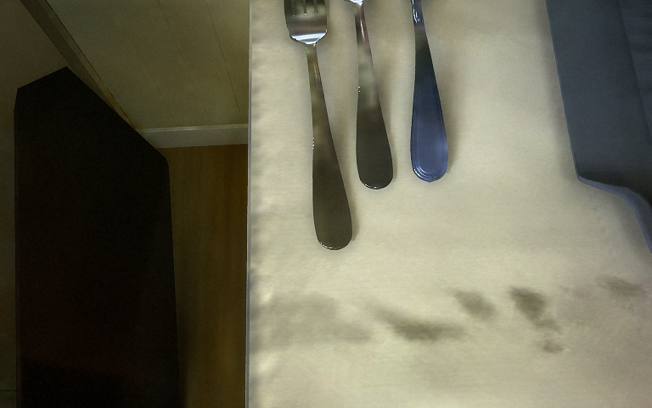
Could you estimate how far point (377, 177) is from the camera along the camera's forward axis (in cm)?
29.2

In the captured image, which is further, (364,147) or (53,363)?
(53,363)

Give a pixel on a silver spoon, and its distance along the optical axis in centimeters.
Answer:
(422, 131), 29.6 centimeters

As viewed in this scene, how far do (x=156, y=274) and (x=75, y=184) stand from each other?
300 mm

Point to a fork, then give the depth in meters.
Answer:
[300, 31], 0.328 meters

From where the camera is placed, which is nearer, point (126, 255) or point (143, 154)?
point (126, 255)

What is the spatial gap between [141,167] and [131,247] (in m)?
0.220

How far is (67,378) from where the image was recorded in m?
0.700

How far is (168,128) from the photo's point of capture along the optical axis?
4.072ft

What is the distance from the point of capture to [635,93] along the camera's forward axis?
0.961 ft

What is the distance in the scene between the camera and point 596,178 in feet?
0.897

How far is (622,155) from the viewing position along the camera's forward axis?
27.9cm

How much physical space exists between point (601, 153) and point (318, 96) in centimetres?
15.9

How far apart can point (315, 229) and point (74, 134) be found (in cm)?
75.2

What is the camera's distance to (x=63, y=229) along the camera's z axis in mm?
780

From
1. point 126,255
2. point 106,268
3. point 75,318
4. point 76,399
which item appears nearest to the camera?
point 76,399

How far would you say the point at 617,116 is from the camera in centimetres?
28.8

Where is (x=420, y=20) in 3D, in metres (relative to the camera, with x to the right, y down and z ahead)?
(0.059, -0.115, 0.321)

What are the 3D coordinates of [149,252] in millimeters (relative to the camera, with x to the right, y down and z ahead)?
(-364, 101, 1059)
